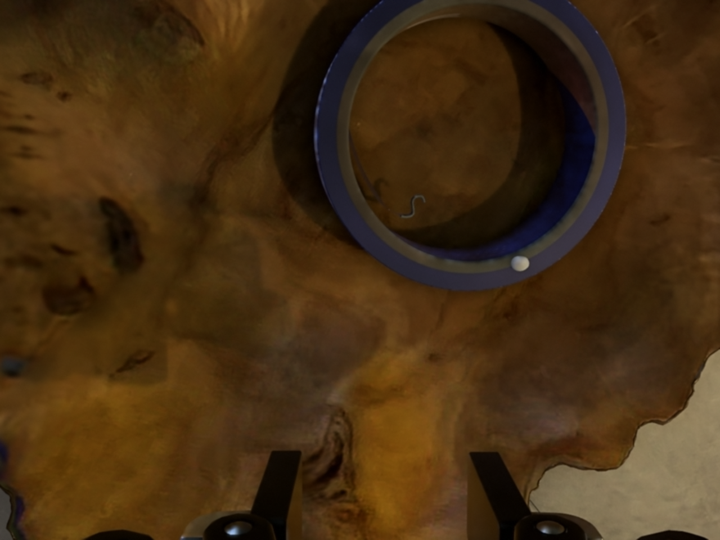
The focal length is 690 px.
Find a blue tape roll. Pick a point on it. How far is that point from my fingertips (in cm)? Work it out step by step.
Where the fingertips would meet: pixel (384, 489), depth ≈ 16.3 cm
Blue tape roll: pixel (580, 178), depth ≈ 21.7 cm
Ahead = object depth - fingertip depth = 21.7 - 16.3 = 5.4 cm
Right of the fingertips ≈ 6.3 cm
Down from the fingertips ≈ -8.1 cm
Straight-line distance = sqrt(ahead^2 + right^2 + down^2) = sqrt(5.4^2 + 6.3^2 + (-8.1)^2) = 11.6 cm
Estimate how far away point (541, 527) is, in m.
0.116
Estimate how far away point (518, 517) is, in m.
0.126
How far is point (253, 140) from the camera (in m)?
0.223
